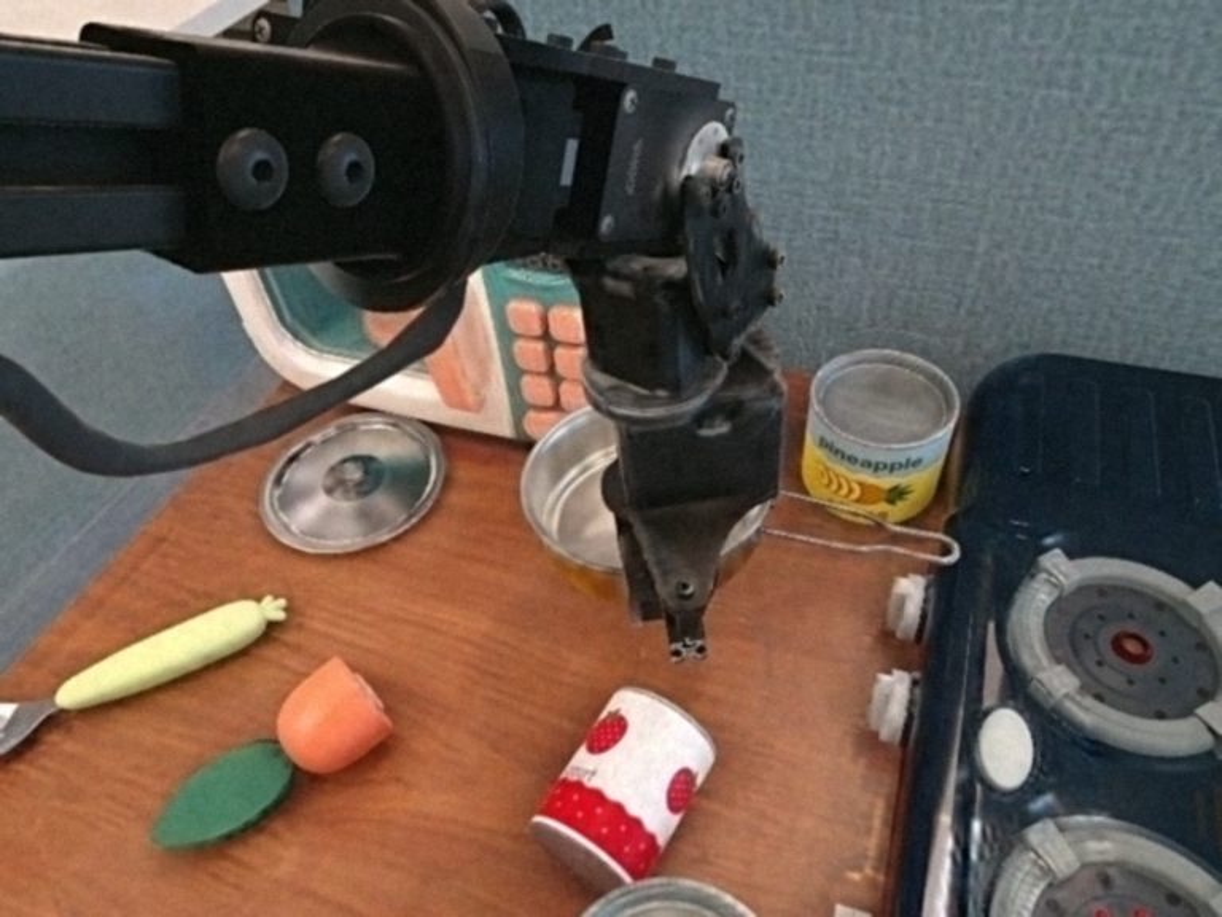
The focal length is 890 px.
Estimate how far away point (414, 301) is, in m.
0.135
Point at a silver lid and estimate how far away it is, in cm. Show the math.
Location: (365, 478)
Endpoints: (261, 514), (445, 452)
Size in pixels = √((445 - 261)² + (514 - 452)²) = 194 px
Real size ≈ 9.9 cm
Distance = focal length · real size / size in pixels = 890 · 9.9 / 194 = 45.4 cm
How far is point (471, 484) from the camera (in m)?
0.466
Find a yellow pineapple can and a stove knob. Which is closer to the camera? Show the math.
Yellow pineapple can: at (869, 456), depth ≈ 39.4 cm
Stove knob: at (890, 720), depth ≈ 33.3 cm
Depths: 33.3 < 39.4
Closer: stove knob
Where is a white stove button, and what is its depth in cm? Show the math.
Location: (995, 761)
Endpoints: (1004, 708), (1004, 791)
Size in pixels = 791 - 708 = 83 px
Real size ≈ 2.9 cm
Distance = focal length · real size / size in pixels = 890 · 2.9 / 83 = 31.1 cm
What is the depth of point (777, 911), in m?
0.315
